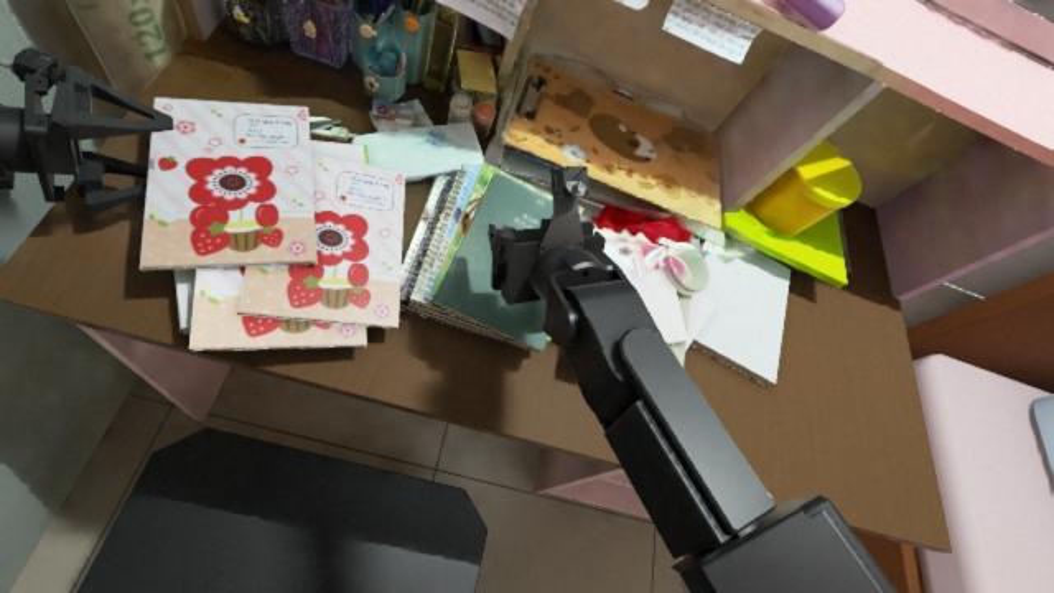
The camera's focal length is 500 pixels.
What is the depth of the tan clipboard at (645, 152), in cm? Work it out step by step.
True size ≈ 33.5 cm
Opposite edges: (519, 99), (719, 183)
Size in the image = √((719 − 519)² + (183 − 99)²) = 217 px
Distance from the camera = focal length × true size ÷ size in the image = 500 × 33.5 ÷ 217 = 77.2 cm
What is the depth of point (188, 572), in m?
0.81
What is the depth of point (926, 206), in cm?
88.9
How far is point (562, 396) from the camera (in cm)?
62.3
